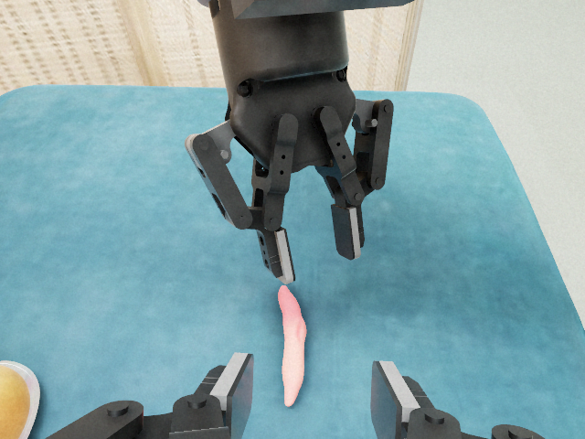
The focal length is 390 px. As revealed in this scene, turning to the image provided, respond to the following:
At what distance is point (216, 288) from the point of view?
34.5cm

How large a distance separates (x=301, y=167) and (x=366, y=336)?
0.156 m

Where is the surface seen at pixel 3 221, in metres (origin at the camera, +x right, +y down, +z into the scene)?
(-0.304, 0.002, 0.406)

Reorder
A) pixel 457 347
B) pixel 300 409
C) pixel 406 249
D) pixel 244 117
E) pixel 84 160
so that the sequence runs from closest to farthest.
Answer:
1. pixel 244 117
2. pixel 300 409
3. pixel 457 347
4. pixel 406 249
5. pixel 84 160

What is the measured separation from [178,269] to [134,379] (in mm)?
101

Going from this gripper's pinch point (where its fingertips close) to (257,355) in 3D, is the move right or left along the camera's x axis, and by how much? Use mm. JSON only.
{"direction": "left", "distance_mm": 35}

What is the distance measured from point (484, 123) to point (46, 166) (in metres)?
0.550

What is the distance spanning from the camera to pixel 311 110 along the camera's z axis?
23.1cm

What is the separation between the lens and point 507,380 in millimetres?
285

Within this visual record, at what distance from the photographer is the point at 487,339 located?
307 mm

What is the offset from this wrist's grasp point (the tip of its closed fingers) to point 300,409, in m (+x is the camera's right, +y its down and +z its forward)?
(-0.001, 0.075, 0.137)

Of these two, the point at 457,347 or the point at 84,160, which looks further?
the point at 84,160

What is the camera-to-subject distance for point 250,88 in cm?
21.6

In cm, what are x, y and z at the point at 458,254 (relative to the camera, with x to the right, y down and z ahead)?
(15.6, 3.3, 36.2)

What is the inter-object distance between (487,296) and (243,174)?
27.8 cm

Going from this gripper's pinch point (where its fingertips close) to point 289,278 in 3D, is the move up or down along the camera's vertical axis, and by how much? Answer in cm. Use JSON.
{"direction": "up", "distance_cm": 2.3}

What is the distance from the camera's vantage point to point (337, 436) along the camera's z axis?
0.866 ft

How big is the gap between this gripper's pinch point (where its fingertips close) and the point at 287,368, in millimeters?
150

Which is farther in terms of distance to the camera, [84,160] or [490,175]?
[84,160]

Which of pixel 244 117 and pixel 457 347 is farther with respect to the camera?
pixel 457 347

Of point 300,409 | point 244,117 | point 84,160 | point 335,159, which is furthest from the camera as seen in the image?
point 84,160

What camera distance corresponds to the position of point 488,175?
0.434 meters

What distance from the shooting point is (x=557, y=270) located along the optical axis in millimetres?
348

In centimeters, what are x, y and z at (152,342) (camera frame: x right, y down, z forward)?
(-11.4, 10.0, 31.3)

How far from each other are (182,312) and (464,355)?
23.1cm

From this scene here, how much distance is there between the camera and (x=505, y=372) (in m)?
0.289

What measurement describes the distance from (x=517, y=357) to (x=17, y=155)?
1.891ft
